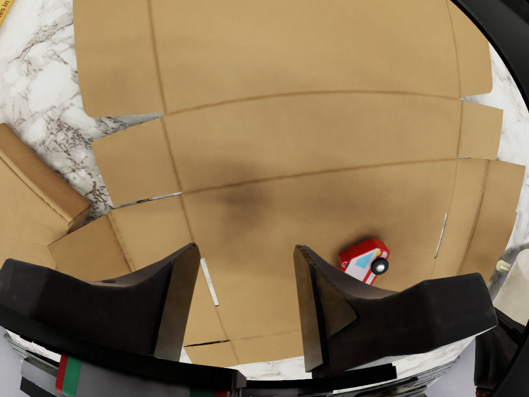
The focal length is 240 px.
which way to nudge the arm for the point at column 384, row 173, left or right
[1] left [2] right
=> 2
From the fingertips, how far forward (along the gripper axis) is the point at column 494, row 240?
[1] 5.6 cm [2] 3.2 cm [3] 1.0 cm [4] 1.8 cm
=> 2
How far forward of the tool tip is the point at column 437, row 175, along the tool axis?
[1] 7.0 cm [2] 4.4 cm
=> 1
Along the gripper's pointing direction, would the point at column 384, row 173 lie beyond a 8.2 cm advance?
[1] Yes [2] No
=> 2
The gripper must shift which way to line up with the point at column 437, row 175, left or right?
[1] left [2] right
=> 2
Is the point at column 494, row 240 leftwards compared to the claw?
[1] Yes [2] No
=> 2
